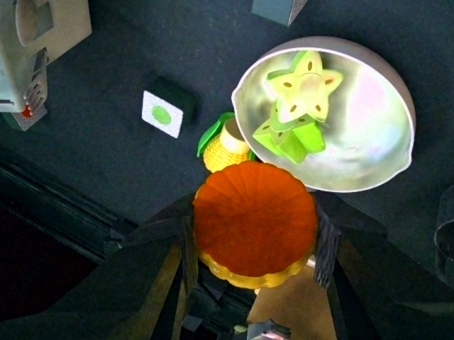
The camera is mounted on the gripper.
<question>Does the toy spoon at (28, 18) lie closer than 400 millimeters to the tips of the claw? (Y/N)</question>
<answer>Y</answer>
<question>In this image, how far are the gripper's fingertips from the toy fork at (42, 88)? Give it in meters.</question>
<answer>Around 0.202 meters to the toy fork at (42, 88).</answer>
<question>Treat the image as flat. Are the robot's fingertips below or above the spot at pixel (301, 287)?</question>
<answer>The robot's fingertips appear above the spot at pixel (301, 287) in the image.</answer>
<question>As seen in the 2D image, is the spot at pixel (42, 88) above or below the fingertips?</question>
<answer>In the 2D image, the spot at pixel (42, 88) is above the fingertips.</answer>
